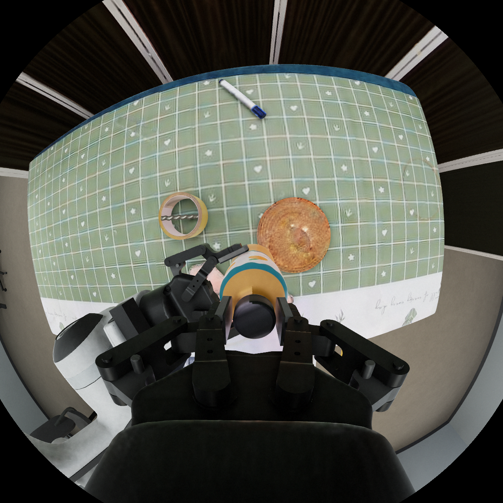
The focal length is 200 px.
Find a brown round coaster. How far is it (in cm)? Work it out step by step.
Location: (301, 220)
Edge pixels: (271, 205), (319, 262)
Size in pixels = sqrt((319 - 271)**2 + (262 - 205)**2) = 75 px
Physical size ~ 15.5 cm
Depth = focal length * physical size / size in pixels = 200 * 15.5 / 75 = 41.3 cm
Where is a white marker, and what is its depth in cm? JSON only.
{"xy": [235, 92], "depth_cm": 34.5}
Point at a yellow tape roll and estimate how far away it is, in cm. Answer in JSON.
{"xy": [171, 202], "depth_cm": 37.4}
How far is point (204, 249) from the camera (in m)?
0.236
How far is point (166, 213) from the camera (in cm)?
37.9
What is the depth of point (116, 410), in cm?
16.0
